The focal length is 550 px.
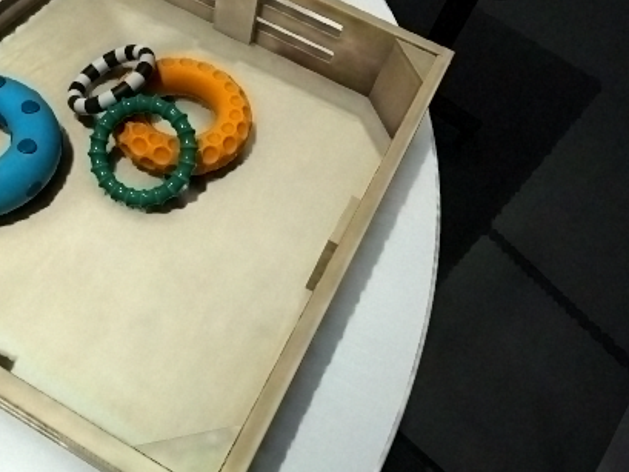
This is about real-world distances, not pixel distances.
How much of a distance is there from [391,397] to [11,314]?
0.196 metres

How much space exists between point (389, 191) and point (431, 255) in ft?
0.161

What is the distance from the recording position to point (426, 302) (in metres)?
0.320

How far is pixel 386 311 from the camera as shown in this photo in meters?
0.310

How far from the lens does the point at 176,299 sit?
279 mm

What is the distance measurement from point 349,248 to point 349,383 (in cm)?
7.3

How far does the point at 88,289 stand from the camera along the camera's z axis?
0.269 meters

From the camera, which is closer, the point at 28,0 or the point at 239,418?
the point at 239,418

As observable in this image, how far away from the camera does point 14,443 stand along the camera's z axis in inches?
8.89

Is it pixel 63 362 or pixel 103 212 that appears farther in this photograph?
pixel 103 212

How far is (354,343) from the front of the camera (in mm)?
295

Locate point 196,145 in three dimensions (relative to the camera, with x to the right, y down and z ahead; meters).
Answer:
(-0.066, -0.049, 0.296)

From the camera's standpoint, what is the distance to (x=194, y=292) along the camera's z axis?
28.3cm

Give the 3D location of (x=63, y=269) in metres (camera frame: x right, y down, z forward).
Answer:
(-0.132, 0.018, 0.271)

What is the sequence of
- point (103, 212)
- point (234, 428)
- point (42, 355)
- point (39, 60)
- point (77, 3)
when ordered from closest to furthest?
point (234, 428)
point (42, 355)
point (103, 212)
point (39, 60)
point (77, 3)

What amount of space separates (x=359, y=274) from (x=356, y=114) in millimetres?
122

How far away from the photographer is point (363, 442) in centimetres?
26.9
